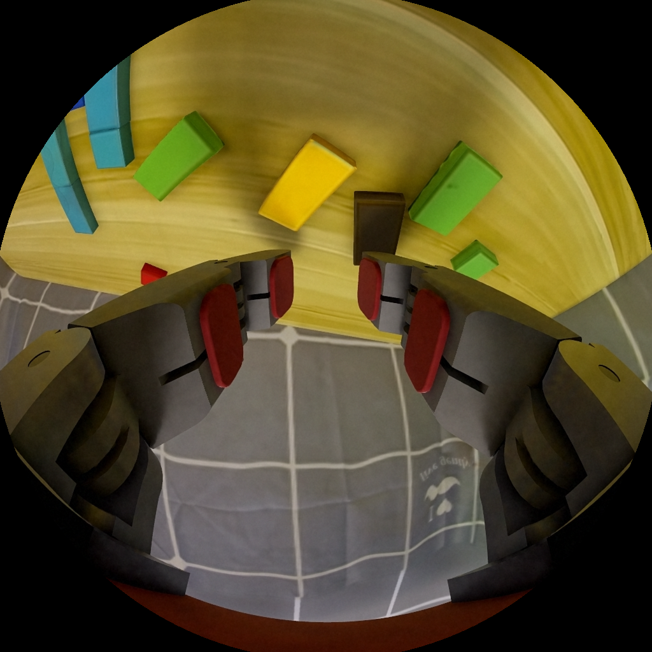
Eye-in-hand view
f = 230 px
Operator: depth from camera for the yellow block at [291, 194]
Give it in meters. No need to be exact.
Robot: Roughly 0.11 meters.
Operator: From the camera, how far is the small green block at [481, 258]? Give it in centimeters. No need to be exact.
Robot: 14 centimeters, roughly.
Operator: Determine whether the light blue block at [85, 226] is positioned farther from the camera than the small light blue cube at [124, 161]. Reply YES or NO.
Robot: YES
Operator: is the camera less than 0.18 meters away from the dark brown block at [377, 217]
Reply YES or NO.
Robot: YES
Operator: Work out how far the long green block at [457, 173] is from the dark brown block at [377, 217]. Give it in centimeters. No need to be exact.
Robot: They're about 6 centimeters apart.
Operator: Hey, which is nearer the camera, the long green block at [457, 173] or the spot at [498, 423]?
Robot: The closer one is the spot at [498, 423].
